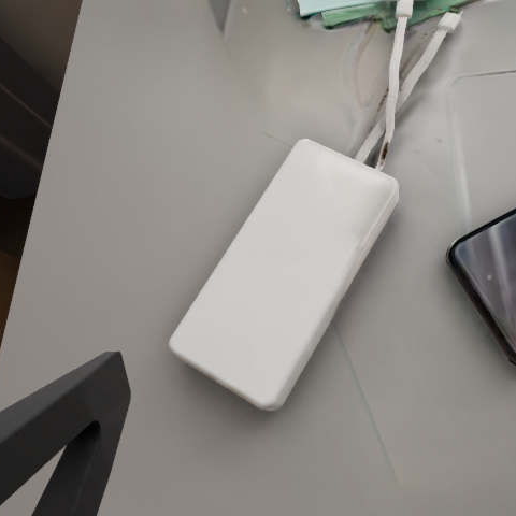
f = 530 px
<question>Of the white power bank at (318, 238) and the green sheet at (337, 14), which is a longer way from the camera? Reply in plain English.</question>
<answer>In this photo, of the white power bank at (318, 238) and the green sheet at (337, 14), the more distant one is the green sheet.</answer>
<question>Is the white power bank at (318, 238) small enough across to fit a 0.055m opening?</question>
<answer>nope</answer>
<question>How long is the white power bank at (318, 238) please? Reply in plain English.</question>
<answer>In the real world, the longest dimension of the white power bank at (318, 238) is about 0.143m.</answer>
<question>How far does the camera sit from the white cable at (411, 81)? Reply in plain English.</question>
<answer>The photo places the white cable at (411, 81) at a depth of 0.333m.</answer>
